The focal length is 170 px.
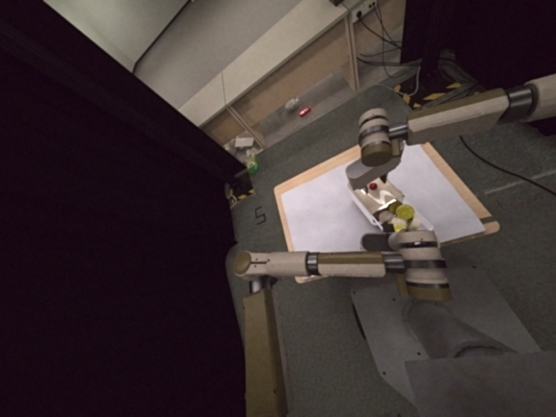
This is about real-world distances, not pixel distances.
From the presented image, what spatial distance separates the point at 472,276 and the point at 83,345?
1.778 meters

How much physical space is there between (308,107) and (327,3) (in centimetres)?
78.0

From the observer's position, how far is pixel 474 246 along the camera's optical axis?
1.054 m

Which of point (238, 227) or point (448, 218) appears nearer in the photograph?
point (448, 218)

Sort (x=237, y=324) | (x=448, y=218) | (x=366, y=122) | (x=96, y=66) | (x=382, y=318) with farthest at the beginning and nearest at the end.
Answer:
1. (x=237, y=324)
2. (x=96, y=66)
3. (x=382, y=318)
4. (x=448, y=218)
5. (x=366, y=122)

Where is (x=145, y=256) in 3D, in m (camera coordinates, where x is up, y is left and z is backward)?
(-0.346, 0.962, -1.264)

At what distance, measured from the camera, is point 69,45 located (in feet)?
3.342

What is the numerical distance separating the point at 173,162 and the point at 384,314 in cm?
201.0

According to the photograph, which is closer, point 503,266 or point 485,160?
point 503,266

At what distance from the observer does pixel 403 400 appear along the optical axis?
3.267 ft

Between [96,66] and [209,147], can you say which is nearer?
[96,66]

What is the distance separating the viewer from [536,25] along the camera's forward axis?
83.1 cm

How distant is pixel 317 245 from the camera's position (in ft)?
2.839

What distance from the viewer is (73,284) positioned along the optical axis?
870mm

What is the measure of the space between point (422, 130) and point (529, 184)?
1.454 meters

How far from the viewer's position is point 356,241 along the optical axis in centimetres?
78.8

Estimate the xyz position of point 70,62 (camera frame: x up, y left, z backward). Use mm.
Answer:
(889, 1258, -1055)

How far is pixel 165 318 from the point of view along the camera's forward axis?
114.0cm

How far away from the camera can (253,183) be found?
2.123 metres

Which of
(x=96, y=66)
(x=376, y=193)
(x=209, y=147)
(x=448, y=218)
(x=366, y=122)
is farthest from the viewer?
(x=209, y=147)

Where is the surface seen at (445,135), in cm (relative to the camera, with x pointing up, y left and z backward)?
(12.1, -27.8, -28.8)

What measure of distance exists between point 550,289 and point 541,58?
3.866 feet

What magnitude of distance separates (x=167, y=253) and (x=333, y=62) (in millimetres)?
2181
